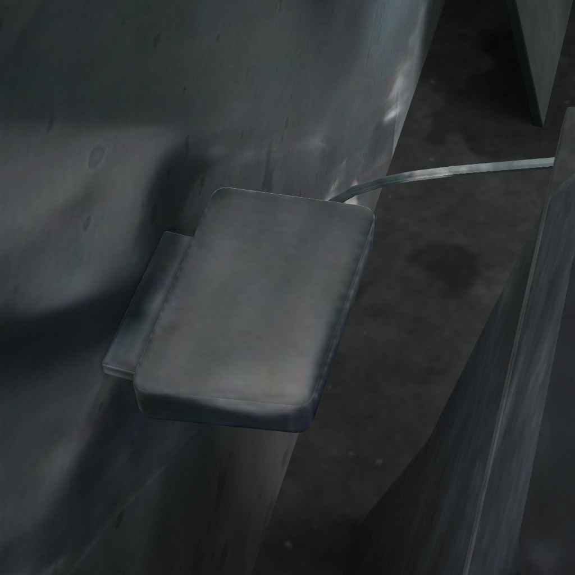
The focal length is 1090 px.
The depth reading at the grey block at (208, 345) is 515 mm.
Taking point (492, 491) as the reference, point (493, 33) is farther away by 1234 mm.
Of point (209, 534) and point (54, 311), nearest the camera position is point (54, 311).
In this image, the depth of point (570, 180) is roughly 526 mm.
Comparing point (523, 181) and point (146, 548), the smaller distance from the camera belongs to point (146, 548).
